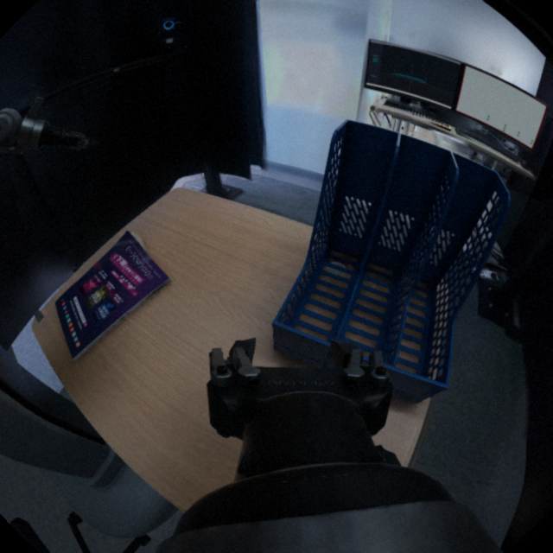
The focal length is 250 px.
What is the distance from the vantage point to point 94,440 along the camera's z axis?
399 millimetres

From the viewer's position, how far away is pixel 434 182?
12.50 inches

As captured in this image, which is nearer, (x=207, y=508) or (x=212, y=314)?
(x=207, y=508)

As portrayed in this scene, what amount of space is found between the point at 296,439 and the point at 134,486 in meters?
0.744

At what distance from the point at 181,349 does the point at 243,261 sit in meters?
0.215

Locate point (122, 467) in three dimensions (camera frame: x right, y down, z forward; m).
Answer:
(-0.418, 0.516, 0.449)

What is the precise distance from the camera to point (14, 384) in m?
0.224

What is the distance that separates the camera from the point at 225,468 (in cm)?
26.8

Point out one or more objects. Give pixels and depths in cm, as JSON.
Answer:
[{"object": "purple magazine", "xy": [116, 288], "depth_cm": 45.2}]

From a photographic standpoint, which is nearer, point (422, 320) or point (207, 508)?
point (207, 508)

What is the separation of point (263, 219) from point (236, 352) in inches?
19.26

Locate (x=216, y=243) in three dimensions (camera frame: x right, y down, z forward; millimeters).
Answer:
(-133, -74, 542)

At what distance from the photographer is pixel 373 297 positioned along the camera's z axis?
446mm

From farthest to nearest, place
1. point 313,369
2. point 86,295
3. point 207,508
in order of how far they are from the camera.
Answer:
1. point 86,295
2. point 313,369
3. point 207,508

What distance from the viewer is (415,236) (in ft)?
1.323

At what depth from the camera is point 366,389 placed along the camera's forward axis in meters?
0.107

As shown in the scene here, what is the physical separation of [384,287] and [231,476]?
42.0cm

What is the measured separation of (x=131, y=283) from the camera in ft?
1.510
